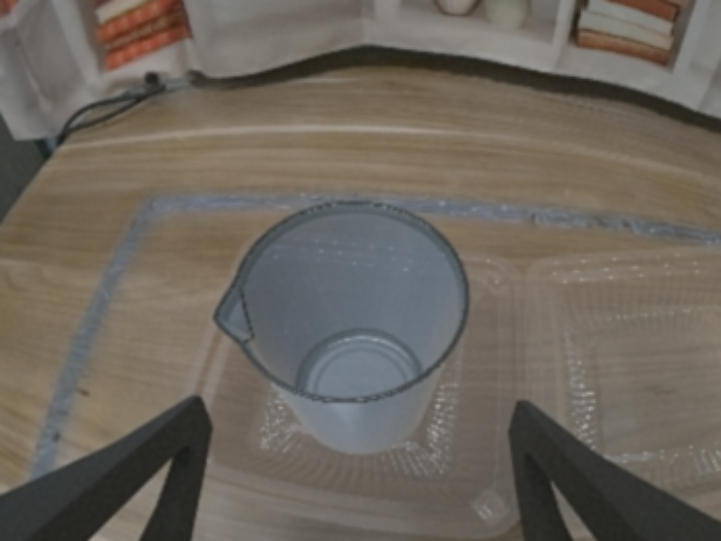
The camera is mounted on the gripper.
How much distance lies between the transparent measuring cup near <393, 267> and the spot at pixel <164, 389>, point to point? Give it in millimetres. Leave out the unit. 147
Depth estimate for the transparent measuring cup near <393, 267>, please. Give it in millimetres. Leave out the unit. 160
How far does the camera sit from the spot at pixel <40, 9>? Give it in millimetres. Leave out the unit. 303
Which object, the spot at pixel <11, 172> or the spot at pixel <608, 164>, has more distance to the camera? spot at pixel <11, 172>
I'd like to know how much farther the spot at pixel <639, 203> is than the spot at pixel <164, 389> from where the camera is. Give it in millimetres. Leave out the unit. 76
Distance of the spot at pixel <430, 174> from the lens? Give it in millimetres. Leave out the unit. 295
